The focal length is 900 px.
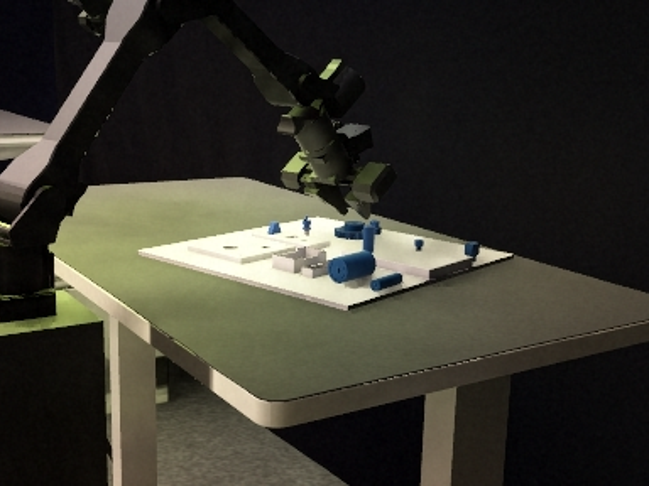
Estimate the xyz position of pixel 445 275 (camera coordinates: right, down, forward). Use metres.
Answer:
(0.158, 0.043, 1.172)

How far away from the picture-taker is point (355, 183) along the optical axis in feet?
4.221

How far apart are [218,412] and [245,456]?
330mm

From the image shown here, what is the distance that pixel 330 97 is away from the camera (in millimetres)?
1249

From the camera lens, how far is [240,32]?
1.135 m

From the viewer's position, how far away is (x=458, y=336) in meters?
0.945

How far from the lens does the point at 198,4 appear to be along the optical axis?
1.053 metres

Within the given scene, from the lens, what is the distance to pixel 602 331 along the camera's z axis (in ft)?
3.218

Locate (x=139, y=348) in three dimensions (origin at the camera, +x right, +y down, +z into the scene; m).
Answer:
(-0.383, 0.219, 1.870)

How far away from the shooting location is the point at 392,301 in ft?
3.512

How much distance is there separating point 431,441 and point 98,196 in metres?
0.963

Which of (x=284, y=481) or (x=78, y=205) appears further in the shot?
(x=284, y=481)

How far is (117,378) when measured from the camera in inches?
73.50

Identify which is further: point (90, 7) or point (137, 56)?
point (90, 7)

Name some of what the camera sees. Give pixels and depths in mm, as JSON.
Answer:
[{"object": "large blue cylinder", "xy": [349, 265], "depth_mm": 1108}, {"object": "white task board", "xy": [262, 257], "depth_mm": 1230}]

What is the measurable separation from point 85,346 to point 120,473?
102.5 centimetres

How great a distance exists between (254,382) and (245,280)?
338mm

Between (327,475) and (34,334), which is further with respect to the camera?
(327,475)
